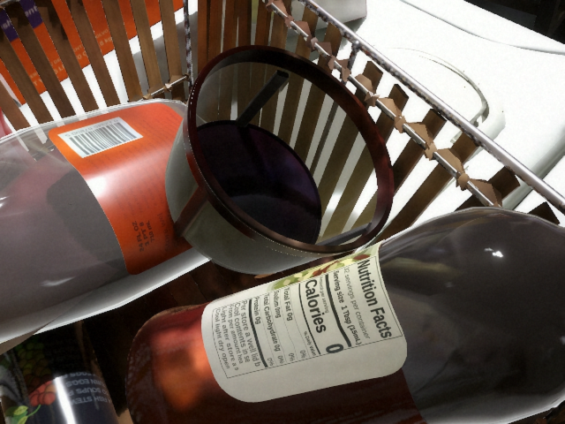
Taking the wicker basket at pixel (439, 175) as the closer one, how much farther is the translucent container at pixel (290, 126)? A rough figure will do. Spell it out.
four centimetres

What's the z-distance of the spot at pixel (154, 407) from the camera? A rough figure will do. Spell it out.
nineteen centimetres

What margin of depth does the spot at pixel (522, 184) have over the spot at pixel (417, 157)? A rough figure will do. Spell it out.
ten centimetres

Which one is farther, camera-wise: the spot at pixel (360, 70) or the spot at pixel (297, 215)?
the spot at pixel (360, 70)

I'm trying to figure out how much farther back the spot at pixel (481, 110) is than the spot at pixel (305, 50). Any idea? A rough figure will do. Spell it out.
seven centimetres

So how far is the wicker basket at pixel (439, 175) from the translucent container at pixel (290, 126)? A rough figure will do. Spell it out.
eight centimetres

